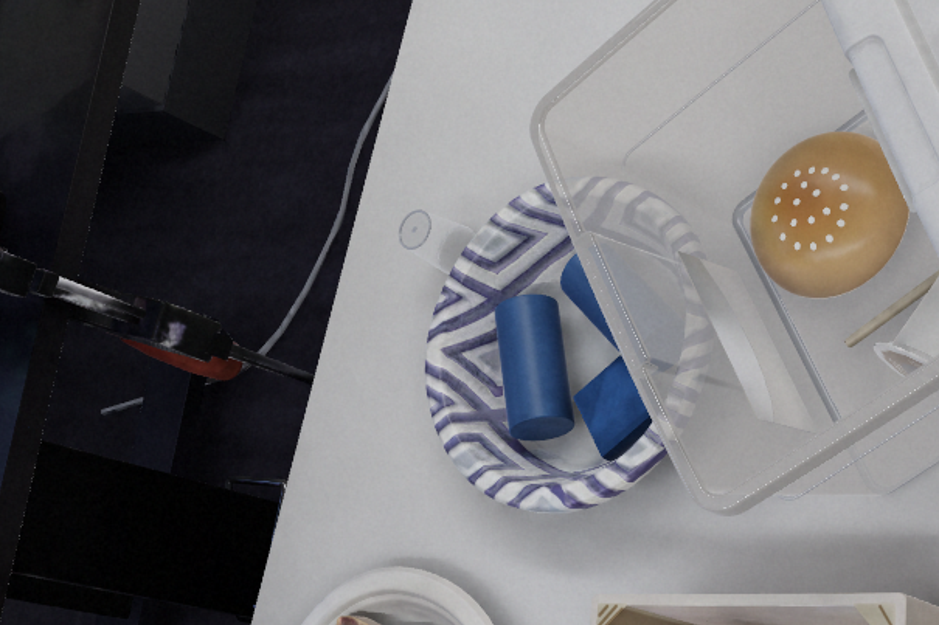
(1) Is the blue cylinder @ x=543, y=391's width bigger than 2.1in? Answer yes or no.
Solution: no
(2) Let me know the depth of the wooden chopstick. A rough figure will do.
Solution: 28in
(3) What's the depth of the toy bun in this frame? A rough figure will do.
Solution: 28in
